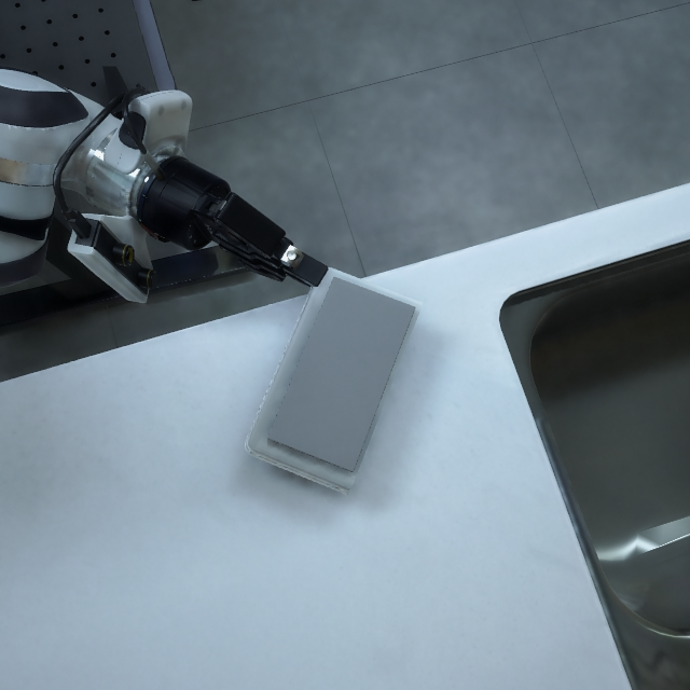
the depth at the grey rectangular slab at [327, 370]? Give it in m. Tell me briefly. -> Close to 0.55 m.
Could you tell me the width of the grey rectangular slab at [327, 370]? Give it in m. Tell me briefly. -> About 0.10 m, judging by the image.
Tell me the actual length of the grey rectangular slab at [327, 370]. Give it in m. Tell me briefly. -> 0.17 m, roughly.
